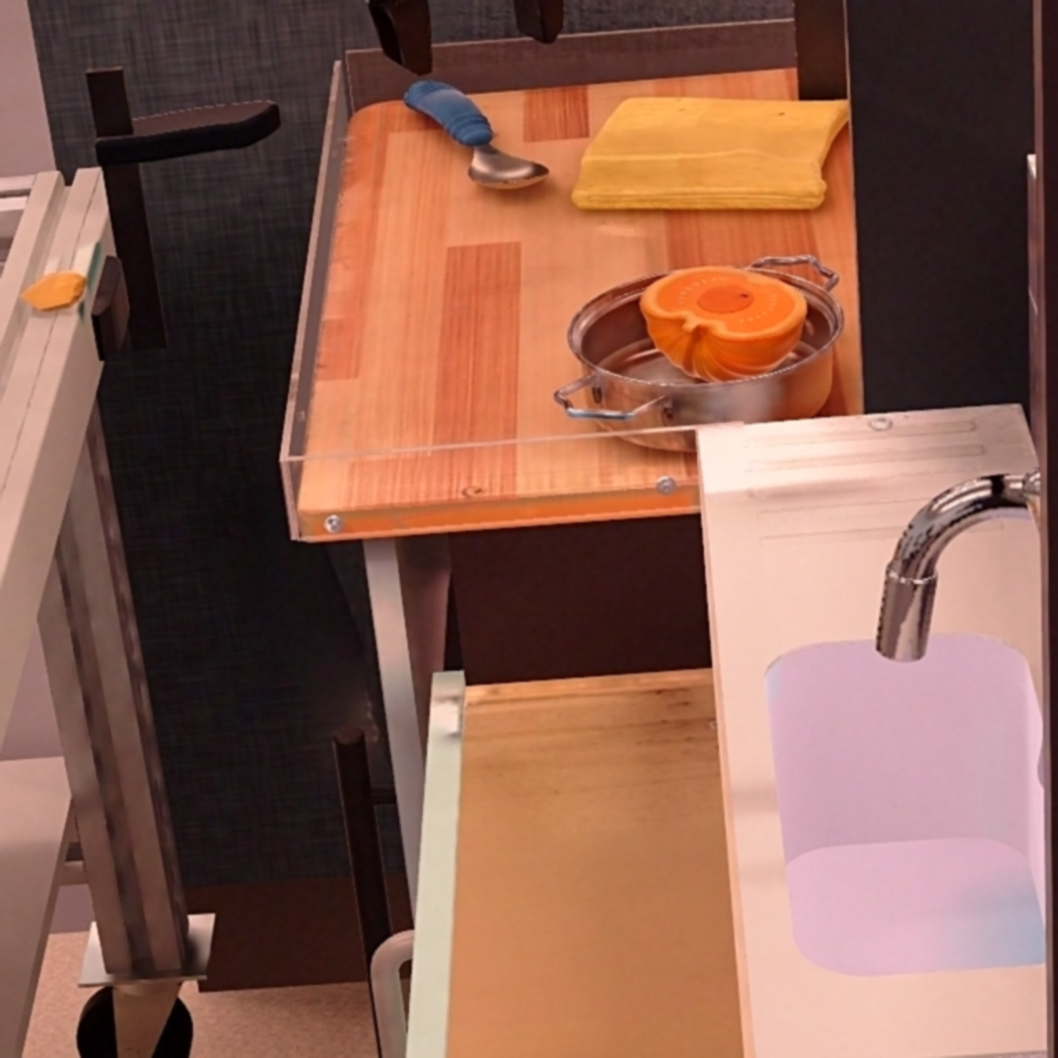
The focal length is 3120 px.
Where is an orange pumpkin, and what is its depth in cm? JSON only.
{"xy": [747, 310], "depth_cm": 112.3}
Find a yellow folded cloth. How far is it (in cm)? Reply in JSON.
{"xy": [701, 141], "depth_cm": 132.6}
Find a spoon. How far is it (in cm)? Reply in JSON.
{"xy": [453, 108], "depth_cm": 136.2}
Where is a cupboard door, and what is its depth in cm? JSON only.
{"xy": [440, 894], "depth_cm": 101.1}
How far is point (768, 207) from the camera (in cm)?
127.6
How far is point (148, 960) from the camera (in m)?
1.59
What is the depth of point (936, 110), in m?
1.01
